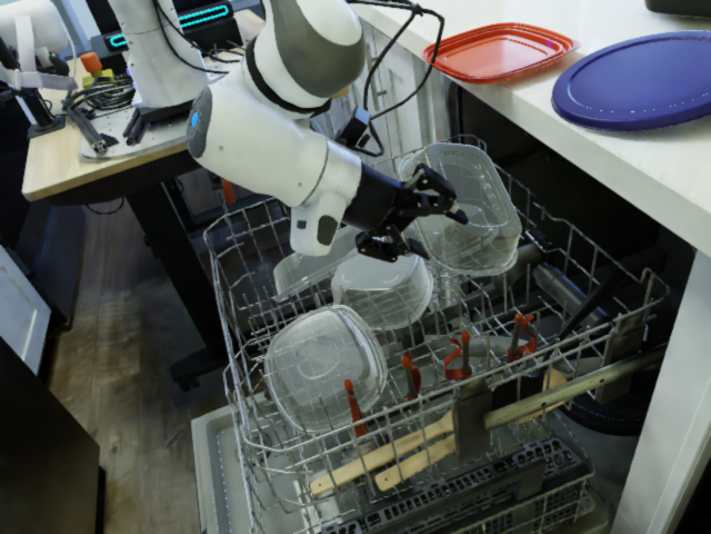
1. How far is the red lid near column 509, row 56 from where the picture was taken?
(a) 1.374 m (b) 0.695 m
(b) 0.695 m
2. Is the dish rack near column 463, row 406 more in the foreground than the blue round lid near column 633, row 91?
(a) Yes (b) No
(b) No
3. Determine whether the point at column 683, row 398 is positioned farther from the camera than the cutlery basket near column 490, row 502.
(a) Yes (b) No
(b) No
4. Which is farther away in this picture, the point at column 127, row 255 or the point at column 100, row 175?
(a) the point at column 127, row 255 (b) the point at column 100, row 175
(a) the point at column 127, row 255
